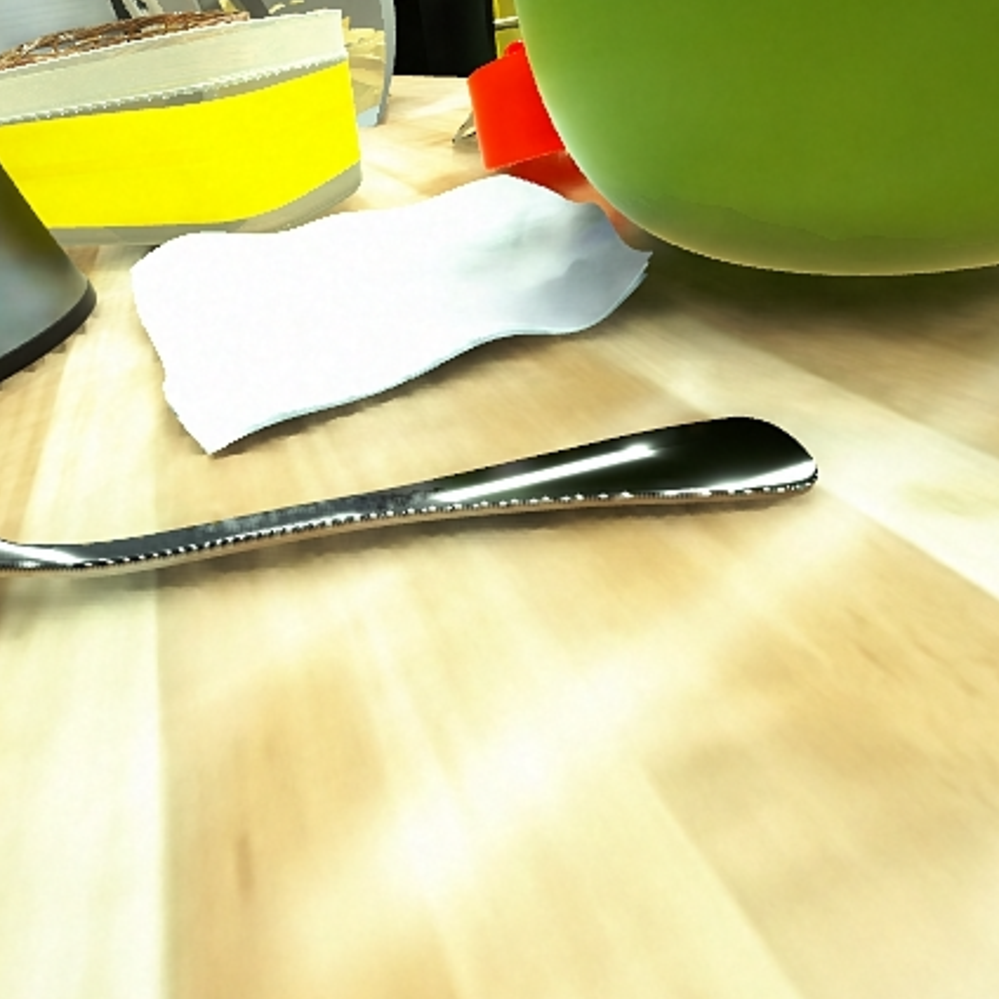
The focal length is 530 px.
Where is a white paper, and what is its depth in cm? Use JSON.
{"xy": [253, 312], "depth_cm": 16.3}
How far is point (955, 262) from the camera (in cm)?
10.5
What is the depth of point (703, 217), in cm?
11.3
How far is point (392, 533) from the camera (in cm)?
9.1
